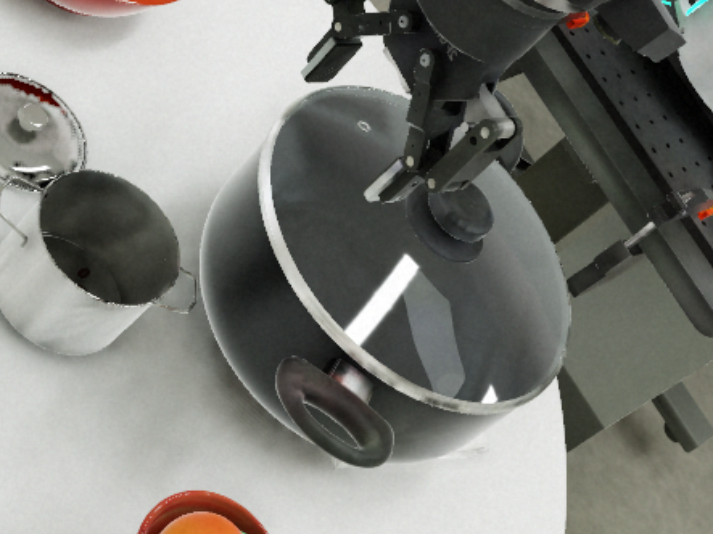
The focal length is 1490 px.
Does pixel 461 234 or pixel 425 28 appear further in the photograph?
pixel 461 234

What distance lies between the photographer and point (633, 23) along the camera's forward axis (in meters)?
0.773

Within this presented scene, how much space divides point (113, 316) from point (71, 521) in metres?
0.118

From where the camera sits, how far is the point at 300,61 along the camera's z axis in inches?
46.58

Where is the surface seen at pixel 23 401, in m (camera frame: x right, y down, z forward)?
(-0.191, 0.077, 0.869)

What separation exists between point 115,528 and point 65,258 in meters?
0.179

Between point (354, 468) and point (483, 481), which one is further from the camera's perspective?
point (483, 481)

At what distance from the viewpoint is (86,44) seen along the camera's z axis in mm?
1050

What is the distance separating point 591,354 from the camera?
80.01 inches

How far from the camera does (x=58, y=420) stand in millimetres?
877

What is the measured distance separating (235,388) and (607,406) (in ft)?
3.644

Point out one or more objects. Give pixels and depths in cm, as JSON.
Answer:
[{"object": "small steel pot", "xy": [129, 225], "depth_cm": 93.1}]

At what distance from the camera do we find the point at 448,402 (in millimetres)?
898

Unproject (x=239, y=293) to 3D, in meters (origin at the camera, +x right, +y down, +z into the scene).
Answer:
(-0.072, 0.016, 0.919)

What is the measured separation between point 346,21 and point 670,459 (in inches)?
70.12

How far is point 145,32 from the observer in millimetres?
1092

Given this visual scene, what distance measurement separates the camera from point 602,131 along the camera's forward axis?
1265 millimetres

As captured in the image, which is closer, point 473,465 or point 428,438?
point 428,438
